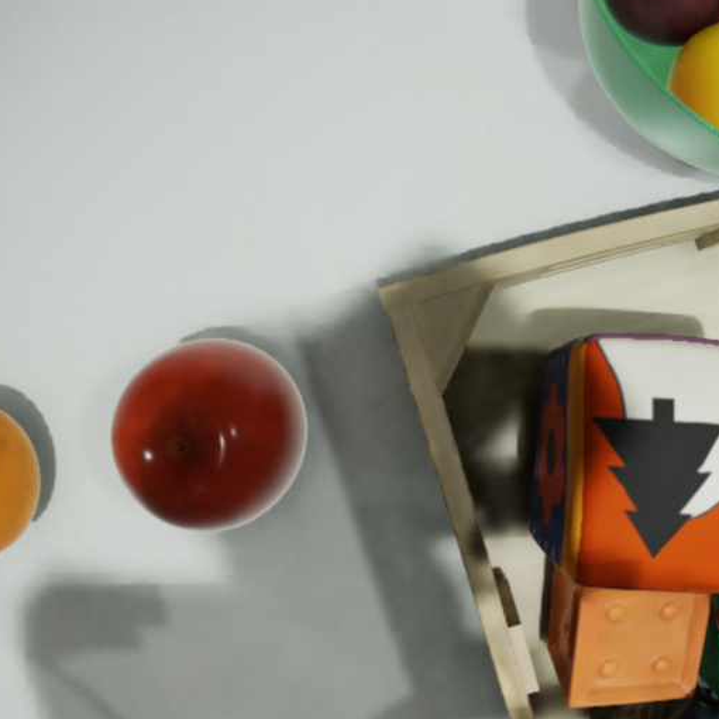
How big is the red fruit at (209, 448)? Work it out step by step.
Real span: about 7.0 cm
Endpoints: (209, 338), (209, 531)
Span in pixels = 531 - 338 = 193 px
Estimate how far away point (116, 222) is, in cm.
25.5
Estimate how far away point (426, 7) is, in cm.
23.7
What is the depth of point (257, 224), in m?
0.254
